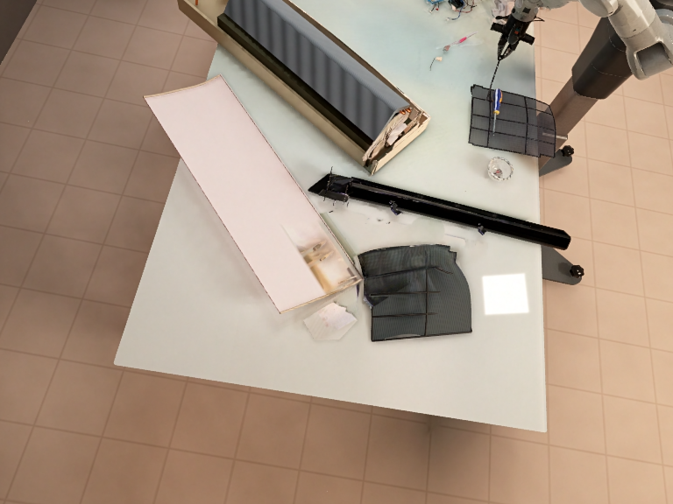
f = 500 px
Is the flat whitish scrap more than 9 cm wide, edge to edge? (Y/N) Y
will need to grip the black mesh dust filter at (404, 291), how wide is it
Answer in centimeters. Edge to edge, the black mesh dust filter at (404, 291) spans about 32 cm.
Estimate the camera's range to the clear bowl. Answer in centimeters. The clear bowl appears at a camera distance of 167 cm.
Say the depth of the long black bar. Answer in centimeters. Looking through the camera, the long black bar is about 153 cm away.
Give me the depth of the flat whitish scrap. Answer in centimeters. The distance from the camera to the flat whitish scrap is 139 cm.
